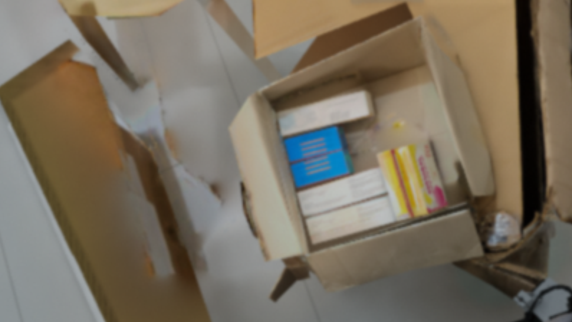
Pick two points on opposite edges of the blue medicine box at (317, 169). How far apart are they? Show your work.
Real size ≈ 9.2 cm
Opposite edges: (293, 176), (350, 160)
Apparent size = √((350 − 293)² + (176 − 160)²) = 59 px
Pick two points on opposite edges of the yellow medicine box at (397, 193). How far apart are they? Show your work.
Real size ≈ 10.5 cm
Opposite edges: (386, 150), (404, 219)
Apparent size = √((404 − 386)² + (219 − 150)²) = 71 px
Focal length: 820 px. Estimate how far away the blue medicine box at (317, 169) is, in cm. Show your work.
Distance = focal length × real size / apparent size = 820 × 9.2 / 59 = 127.9 cm
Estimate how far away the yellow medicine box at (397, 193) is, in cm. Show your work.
Distance = focal length × real size / apparent size = 820 × 10.5 / 71 = 121.3 cm
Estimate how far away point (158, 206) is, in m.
1.709
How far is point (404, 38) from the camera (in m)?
1.272
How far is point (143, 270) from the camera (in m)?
1.678
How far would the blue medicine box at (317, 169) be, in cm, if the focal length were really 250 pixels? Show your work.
Distance = focal length × real size / apparent size = 250 × 9.2 / 59 = 39.0 cm
